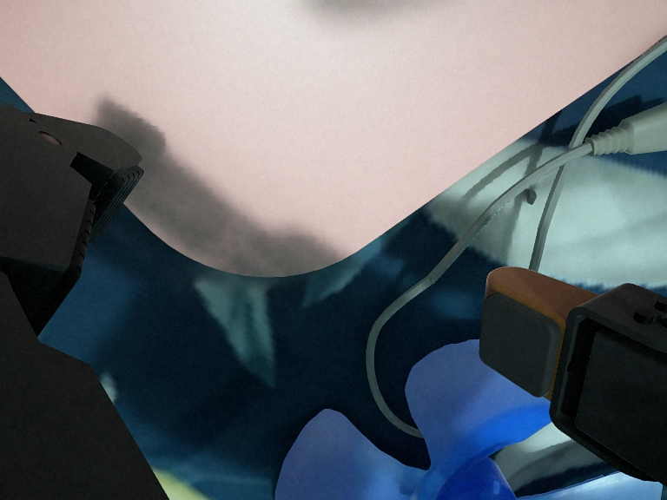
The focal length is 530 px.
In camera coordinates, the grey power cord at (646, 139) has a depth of 19.6 cm.
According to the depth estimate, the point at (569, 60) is 18.7 cm from the camera.
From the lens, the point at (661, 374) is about 10.5 cm away.
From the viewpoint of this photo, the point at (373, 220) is 20.6 cm away.
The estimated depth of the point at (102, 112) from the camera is 17.7 cm.
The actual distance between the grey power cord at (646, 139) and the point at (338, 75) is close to 11.7 cm.
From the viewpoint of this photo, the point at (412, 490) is 28.8 cm away.
